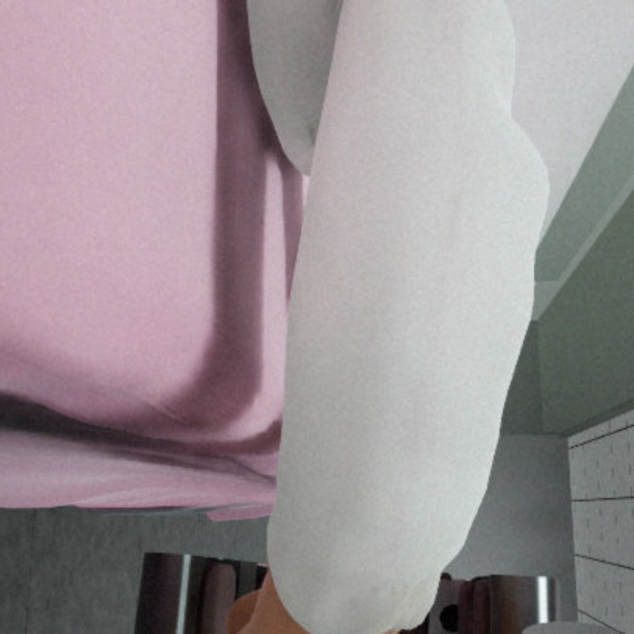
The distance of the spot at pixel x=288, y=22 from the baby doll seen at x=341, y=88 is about 2.9 centimetres.
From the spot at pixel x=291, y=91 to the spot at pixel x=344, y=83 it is 4.4 centimetres.
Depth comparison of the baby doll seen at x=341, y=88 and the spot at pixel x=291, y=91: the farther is the spot at pixel x=291, y=91.
